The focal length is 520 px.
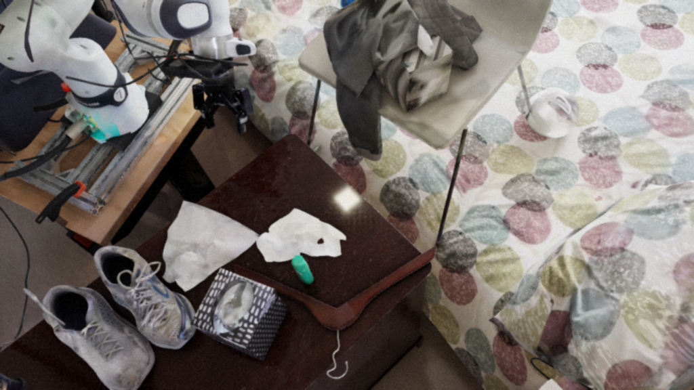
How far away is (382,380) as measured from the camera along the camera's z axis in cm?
173.4

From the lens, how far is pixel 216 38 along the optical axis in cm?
107.7

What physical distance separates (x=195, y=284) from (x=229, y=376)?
206 mm

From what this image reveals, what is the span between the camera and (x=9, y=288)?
2.006m

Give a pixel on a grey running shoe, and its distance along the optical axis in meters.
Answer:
(173, 309), 1.035 meters

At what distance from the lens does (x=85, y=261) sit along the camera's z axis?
6.665 ft

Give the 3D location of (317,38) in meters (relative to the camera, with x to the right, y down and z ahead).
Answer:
(-0.074, -0.394, 1.313)

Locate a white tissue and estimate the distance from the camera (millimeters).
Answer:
[206, 245], 1127 millimeters

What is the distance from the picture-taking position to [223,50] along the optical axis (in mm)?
1093

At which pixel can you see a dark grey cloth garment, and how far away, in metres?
[378, 27], 1.088 metres

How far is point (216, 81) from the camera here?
3.673 ft

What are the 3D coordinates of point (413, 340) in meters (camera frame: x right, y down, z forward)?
(0.206, 0.451, 1.607)

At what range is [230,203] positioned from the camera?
1.191 m

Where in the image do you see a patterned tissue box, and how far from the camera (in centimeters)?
(223, 308), 94.9 centimeters

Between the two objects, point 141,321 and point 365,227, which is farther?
point 365,227

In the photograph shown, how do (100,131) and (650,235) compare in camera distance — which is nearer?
(650,235)

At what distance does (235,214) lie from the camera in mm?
1176

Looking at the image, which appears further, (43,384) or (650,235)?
(650,235)

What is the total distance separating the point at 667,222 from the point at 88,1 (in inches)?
53.70

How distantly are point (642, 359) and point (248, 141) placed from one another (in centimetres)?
165.6

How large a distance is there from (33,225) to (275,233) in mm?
1500
